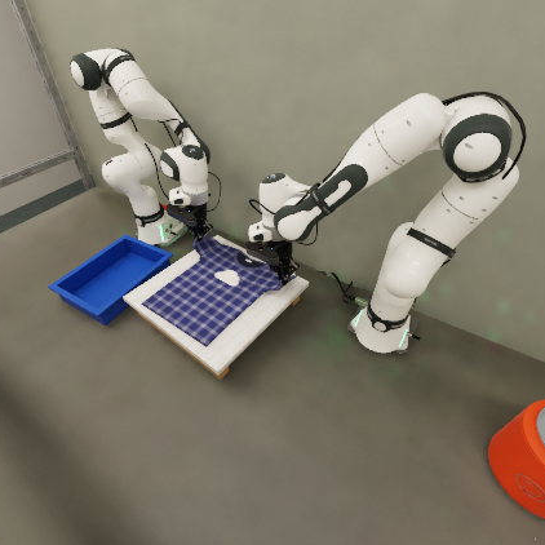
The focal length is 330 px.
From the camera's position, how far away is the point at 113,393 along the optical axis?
95.6 centimetres

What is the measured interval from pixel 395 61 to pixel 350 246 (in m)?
0.57

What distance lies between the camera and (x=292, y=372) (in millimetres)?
1025

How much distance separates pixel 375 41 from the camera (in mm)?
833

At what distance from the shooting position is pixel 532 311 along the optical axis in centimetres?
101.4

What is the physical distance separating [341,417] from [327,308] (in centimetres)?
40.8

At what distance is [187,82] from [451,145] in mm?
958

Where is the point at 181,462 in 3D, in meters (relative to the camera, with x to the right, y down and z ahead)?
(-0.234, 0.489, 0.823)

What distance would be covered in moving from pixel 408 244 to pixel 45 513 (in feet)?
3.48

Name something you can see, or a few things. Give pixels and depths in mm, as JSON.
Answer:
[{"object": "board", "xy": [217, 355], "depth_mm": 953}, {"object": "tub", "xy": [87, 289], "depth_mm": 1265}]

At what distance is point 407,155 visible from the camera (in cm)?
69.1

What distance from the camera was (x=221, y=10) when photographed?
3.208 feet

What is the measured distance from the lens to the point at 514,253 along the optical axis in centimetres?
94.7

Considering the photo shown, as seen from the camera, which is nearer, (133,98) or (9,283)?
(133,98)

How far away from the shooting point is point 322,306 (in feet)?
4.04

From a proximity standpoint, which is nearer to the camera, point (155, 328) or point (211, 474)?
point (211, 474)

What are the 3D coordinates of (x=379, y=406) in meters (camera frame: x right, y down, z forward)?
(0.302, 0.384, 0.954)

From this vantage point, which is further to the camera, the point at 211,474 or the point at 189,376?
the point at 189,376
